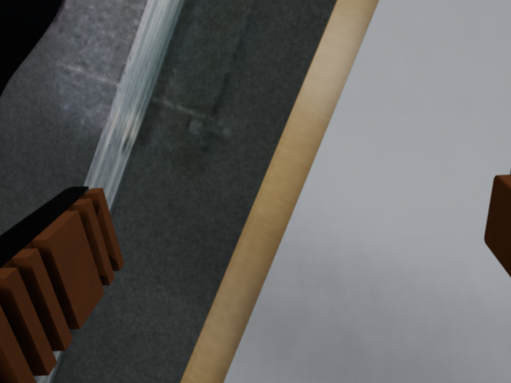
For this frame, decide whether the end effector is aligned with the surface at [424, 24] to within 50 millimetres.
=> nope
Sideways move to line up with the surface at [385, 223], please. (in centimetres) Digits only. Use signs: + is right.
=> 5.2
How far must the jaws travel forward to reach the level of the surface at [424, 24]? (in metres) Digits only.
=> 0.200
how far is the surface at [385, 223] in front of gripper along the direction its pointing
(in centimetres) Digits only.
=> 15.5
